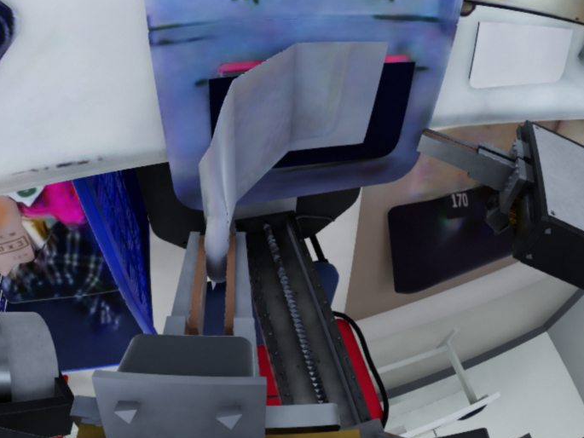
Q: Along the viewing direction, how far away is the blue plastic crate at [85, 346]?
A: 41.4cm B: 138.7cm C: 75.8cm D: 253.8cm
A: C: 75.8cm
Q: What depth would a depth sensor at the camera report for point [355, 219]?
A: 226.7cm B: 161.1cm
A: B: 161.1cm
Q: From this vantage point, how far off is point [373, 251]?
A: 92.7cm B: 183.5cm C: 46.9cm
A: B: 183.5cm
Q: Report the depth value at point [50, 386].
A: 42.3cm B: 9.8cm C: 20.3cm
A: C: 20.3cm
